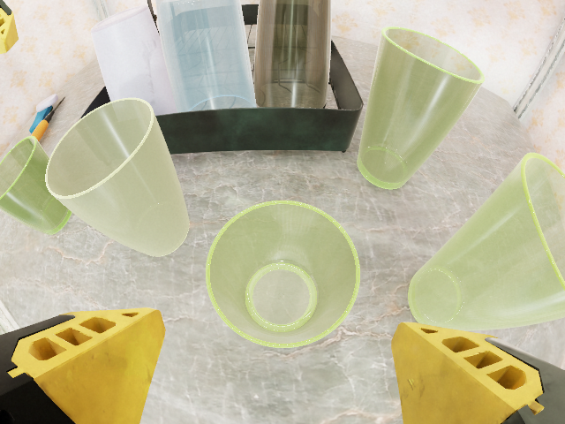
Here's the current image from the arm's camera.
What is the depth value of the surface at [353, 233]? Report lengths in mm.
It's about 208 mm away.
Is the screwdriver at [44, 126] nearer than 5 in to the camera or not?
no
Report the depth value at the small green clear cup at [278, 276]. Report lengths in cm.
That's 18.3 cm.
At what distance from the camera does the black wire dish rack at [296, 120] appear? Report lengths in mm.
Its depth is about 192 mm.
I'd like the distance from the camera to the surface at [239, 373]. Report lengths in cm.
15.0 cm.
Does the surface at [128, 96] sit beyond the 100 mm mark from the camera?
yes
